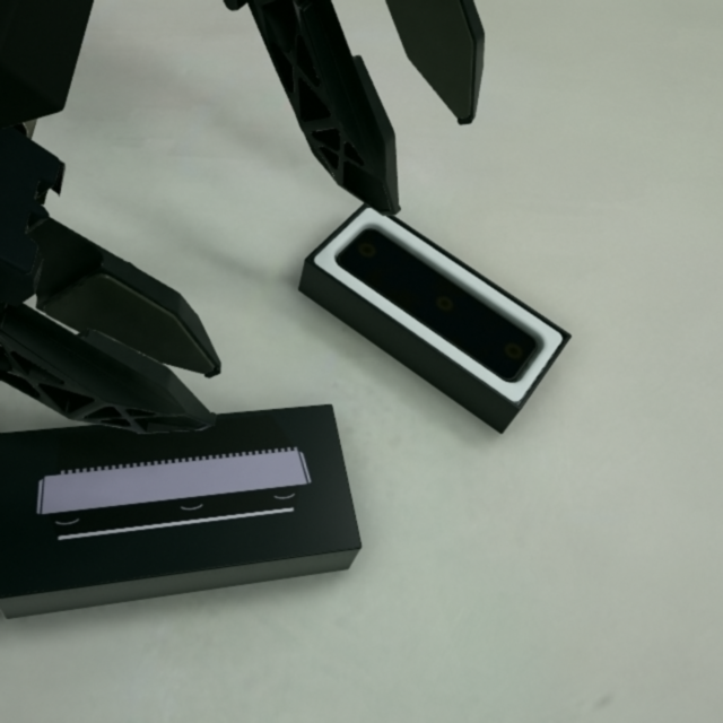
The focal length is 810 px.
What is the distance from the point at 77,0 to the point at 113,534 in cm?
16.4

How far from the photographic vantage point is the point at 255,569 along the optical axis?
26.0cm

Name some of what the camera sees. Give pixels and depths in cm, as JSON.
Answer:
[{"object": "black box", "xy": [398, 328], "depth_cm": 31.7}]

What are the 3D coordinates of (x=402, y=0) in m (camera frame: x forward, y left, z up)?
(0.275, -0.014, 0.122)

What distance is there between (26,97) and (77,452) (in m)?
0.16

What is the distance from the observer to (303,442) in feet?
0.92

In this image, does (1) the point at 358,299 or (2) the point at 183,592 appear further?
(1) the point at 358,299

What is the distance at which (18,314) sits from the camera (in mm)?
186

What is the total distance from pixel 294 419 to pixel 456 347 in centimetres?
7.5

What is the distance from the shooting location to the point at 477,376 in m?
0.31

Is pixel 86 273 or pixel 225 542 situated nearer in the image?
pixel 86 273

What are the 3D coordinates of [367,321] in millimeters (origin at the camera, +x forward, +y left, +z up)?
(326, -2, 16)

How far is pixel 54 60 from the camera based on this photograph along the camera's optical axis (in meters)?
0.12

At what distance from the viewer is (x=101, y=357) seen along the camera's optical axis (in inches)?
7.80

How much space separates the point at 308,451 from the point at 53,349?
0.350 feet

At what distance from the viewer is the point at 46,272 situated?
21.4cm

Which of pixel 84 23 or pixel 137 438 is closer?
pixel 84 23

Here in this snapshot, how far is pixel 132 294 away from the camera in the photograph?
21.2 centimetres
